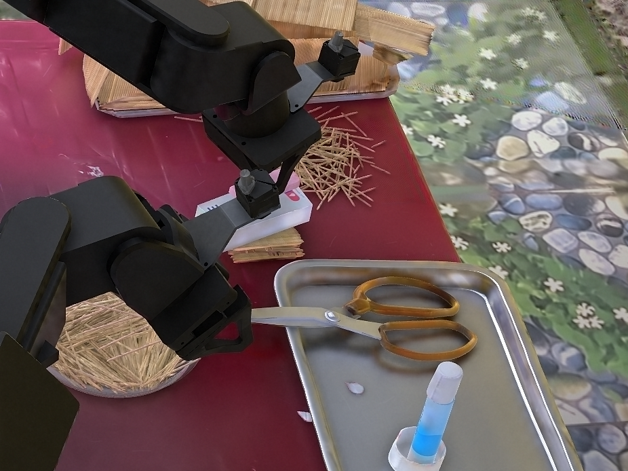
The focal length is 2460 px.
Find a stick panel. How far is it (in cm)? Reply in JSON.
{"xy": [234, 256], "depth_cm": 216.0}
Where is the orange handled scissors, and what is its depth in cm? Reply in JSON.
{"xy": [272, 317], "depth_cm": 208.0}
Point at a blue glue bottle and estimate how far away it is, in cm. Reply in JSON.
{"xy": [433, 414], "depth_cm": 197.2}
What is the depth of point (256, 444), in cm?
199.6
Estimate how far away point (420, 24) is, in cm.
239.3
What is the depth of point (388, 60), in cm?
238.0
